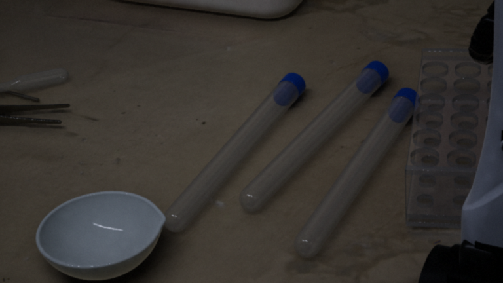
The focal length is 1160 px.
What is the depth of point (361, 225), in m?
0.620
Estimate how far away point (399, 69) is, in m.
0.758
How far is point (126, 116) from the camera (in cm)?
73.7
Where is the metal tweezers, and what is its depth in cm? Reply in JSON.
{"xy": [3, 108], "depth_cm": 74.7}
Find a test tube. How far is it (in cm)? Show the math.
Pixel: (317, 221)
Opposite edges: (343, 169), (364, 184)
Span in pixels = sqrt((364 - 343)^2 + (184 - 169)^2) = 26 px
True span: about 1.4 cm
Depth = focal length * true span / span in pixels = 1160 * 1.4 / 26 = 62.5 cm
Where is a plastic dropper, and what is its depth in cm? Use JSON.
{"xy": [63, 75], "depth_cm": 77.6}
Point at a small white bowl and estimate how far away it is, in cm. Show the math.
Pixel: (117, 225)
Opposite edges: (38, 249), (165, 221)
Span in pixels = sqrt((165 - 38)^2 + (249 - 221)^2) = 130 px
True span: about 6.6 cm
Depth = focal length * true span / span in pixels = 1160 * 6.6 / 130 = 58.9 cm
